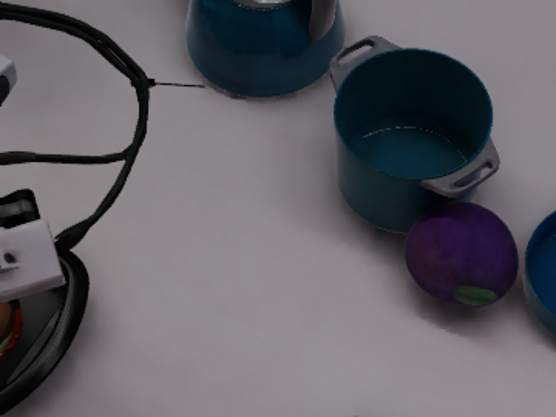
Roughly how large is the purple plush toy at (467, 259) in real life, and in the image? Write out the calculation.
Physical span ≈ 8.1 cm
Endpoints: (422, 214), (503, 295)
Apparent span = √((503 − 422)² + (295 − 214)²) = 115 px
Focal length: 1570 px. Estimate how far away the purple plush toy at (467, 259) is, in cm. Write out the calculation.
Depth = focal length × physical span / apparent span = 1570 × 8.1 / 115 = 110.6 cm
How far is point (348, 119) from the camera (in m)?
1.164
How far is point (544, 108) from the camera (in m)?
1.217
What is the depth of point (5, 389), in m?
1.055
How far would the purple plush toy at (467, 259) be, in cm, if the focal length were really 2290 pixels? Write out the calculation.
Depth = focal length × physical span / apparent span = 2290 × 8.1 / 115 = 161.3 cm
